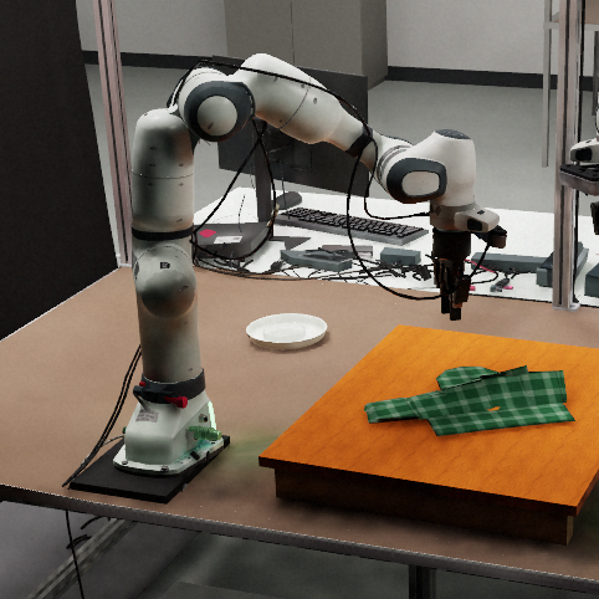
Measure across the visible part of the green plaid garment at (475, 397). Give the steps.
True size ~ 38.6 cm
Opposite edges: (364, 410), (565, 388)
Size in pixels = sqrt((565 - 364)**2 + (410 - 388)**2) = 202 px
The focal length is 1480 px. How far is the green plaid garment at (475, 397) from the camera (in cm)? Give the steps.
Distance from the camera = focal length * true size / size in pixels = 1480 * 38.6 / 202 = 282.8 cm
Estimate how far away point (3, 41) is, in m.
3.284
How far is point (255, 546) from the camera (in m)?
3.973
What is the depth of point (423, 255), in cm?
393.6
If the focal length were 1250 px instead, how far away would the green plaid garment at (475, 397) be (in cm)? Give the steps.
Distance from the camera = focal length * true size / size in pixels = 1250 * 38.6 / 202 = 238.9 cm
